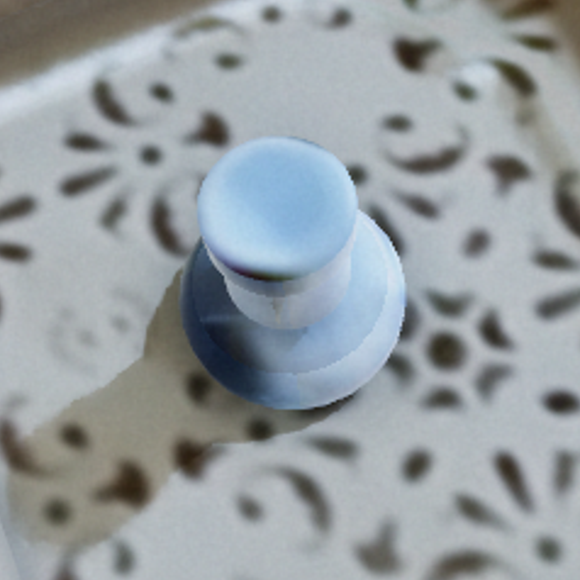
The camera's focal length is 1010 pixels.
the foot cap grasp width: 3.2 cm
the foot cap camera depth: 11.9 cm
